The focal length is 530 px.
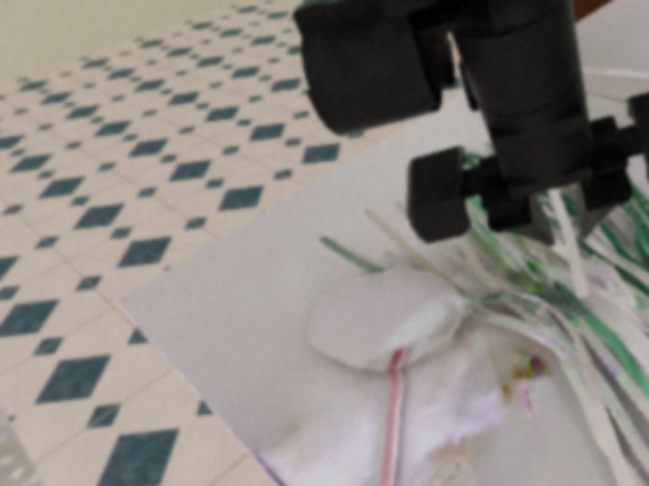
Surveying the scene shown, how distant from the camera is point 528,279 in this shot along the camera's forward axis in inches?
16.46

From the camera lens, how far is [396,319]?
0.427 m

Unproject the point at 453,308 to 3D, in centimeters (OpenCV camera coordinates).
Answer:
(11.8, 5.5, 42.3)

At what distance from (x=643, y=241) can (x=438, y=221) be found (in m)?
0.223

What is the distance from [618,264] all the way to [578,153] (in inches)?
5.98

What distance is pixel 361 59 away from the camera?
25.9 centimetres

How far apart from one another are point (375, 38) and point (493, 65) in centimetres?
5.6

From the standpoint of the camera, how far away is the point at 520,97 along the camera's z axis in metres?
0.245

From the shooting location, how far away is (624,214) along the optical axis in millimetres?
450

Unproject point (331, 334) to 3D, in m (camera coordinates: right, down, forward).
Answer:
(0.020, 0.078, 0.455)

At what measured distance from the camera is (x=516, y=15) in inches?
8.55

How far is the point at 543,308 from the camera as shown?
0.405 metres

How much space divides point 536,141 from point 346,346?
242mm

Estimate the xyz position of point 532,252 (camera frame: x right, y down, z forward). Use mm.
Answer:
(199, 8, 446)

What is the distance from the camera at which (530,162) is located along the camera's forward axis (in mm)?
278

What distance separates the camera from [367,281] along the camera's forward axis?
0.474 m
